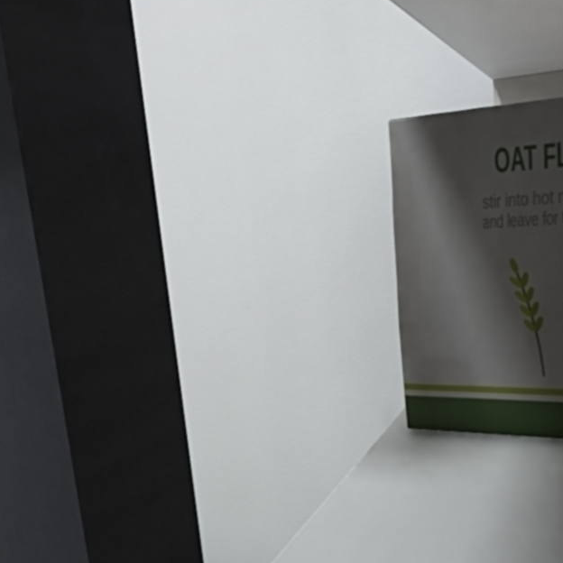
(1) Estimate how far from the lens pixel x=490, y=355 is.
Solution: 26.3 centimetres
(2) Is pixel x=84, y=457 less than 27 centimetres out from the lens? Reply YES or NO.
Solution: YES
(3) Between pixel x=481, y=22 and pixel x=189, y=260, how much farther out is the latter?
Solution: 44.4 centimetres
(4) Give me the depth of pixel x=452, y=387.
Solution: 27.2 centimetres
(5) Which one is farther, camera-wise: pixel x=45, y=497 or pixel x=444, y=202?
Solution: Pixel x=444, y=202
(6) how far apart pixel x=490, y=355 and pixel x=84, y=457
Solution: 16.0 centimetres
